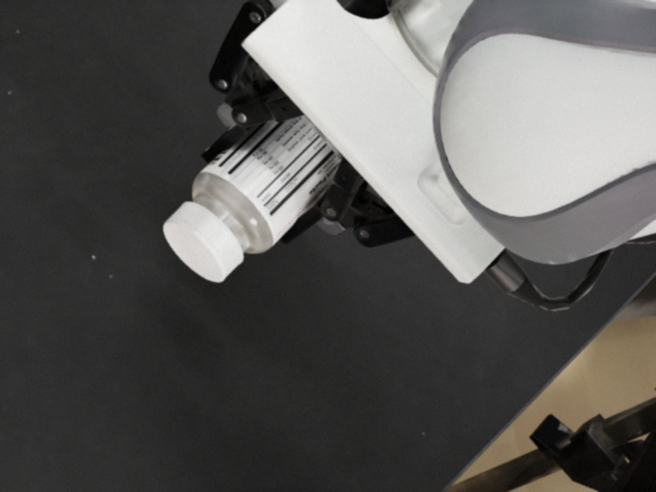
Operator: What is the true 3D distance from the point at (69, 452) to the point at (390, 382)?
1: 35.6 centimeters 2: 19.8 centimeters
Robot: 2
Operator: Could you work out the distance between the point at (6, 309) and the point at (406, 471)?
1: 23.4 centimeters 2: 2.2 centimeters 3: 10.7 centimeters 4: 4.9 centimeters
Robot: 1
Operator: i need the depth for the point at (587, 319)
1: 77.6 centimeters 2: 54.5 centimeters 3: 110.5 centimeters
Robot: 3
